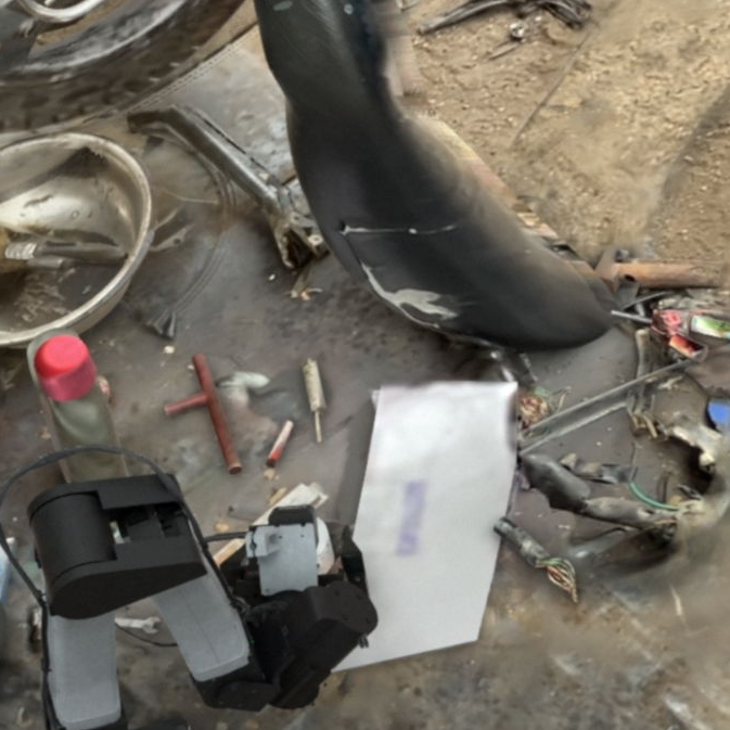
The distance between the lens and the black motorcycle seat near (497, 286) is 2.42 m.
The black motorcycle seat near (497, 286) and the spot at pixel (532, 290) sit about 0.04 m from each other.
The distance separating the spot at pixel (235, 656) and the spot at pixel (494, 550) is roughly 0.36 m.
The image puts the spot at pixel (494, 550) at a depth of 2.33 m.
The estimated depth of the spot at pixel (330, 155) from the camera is 2.33 m.
